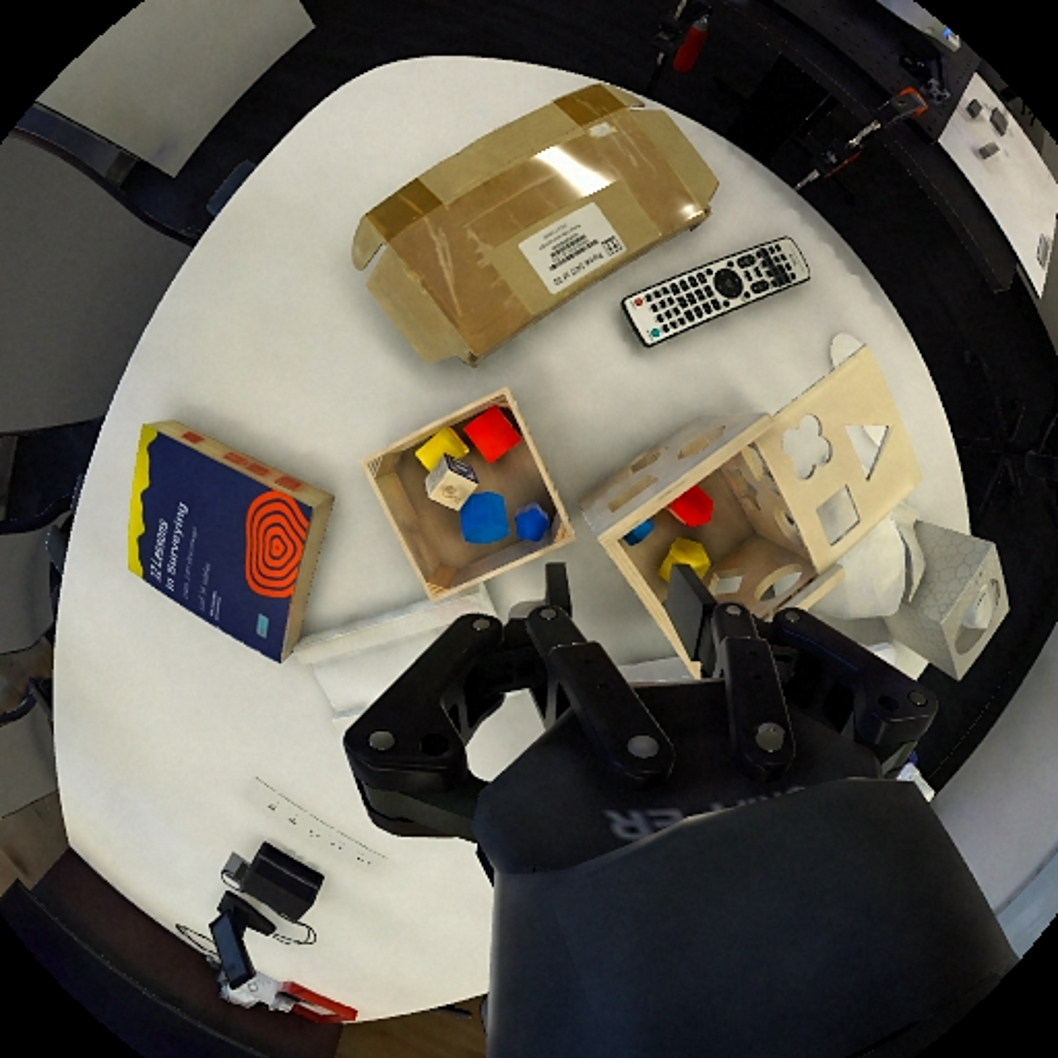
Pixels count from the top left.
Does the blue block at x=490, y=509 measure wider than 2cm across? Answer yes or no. Yes
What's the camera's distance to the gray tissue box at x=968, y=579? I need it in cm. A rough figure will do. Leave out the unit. 29
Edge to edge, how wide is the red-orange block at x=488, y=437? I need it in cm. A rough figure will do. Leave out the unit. 3
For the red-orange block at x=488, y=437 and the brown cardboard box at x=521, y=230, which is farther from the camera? red-orange block
